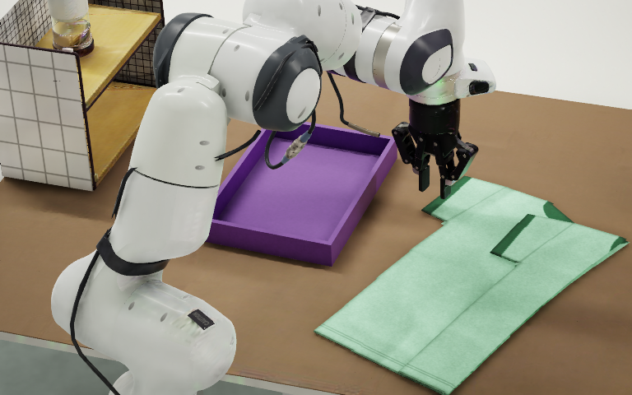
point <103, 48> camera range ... 2.95m
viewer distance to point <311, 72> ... 2.20m
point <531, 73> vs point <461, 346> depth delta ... 0.60m
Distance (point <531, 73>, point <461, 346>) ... 0.74m
